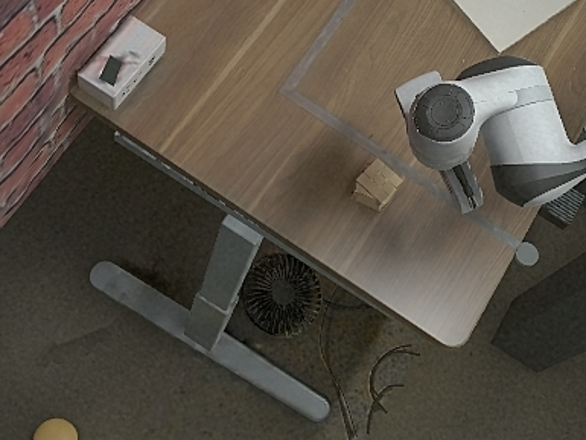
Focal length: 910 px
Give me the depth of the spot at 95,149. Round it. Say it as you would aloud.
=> two hundred thirty-five centimetres
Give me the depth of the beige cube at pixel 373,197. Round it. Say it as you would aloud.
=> one hundred forty-three centimetres
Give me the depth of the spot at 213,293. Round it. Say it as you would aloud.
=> one hundred eighty centimetres
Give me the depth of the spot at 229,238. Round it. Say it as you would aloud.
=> one hundred fifty-one centimetres
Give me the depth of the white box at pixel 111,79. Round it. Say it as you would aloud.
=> one hundred forty-two centimetres
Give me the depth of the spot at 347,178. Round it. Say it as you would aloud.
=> one hundred forty-eight centimetres
